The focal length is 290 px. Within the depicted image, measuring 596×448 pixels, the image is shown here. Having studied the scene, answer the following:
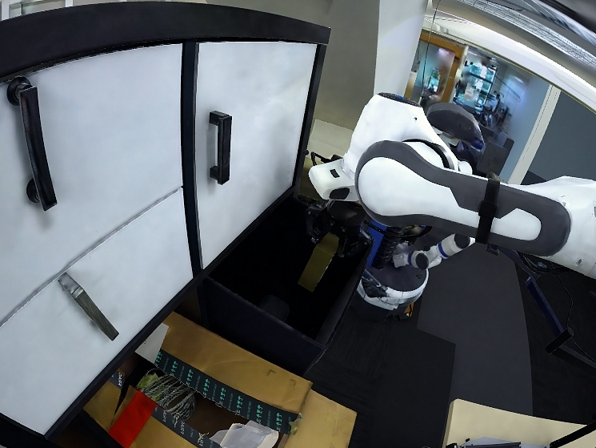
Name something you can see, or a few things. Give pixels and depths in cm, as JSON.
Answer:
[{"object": "coil", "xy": [166, 399], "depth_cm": 52.6}]

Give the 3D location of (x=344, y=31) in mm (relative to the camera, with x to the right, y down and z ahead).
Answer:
(170, -712, 896)

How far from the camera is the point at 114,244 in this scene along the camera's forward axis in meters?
0.251

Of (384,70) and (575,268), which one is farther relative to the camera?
(384,70)

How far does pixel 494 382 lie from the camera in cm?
152.5

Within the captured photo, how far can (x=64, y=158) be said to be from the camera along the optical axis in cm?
16.6

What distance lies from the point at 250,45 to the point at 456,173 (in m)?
0.288

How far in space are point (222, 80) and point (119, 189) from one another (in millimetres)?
170

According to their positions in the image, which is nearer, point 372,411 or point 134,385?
point 134,385

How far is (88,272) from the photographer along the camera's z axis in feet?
0.740

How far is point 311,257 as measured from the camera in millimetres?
588

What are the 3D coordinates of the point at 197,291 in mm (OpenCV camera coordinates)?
(-166, 111, 447)

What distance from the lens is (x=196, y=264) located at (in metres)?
0.416

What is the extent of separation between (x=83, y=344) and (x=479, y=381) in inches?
87.70

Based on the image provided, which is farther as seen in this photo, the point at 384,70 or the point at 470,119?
the point at 384,70

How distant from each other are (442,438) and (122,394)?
1702 mm

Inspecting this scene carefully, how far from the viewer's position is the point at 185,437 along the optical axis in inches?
11.70

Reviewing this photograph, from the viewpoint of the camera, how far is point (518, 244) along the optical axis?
0.739 ft
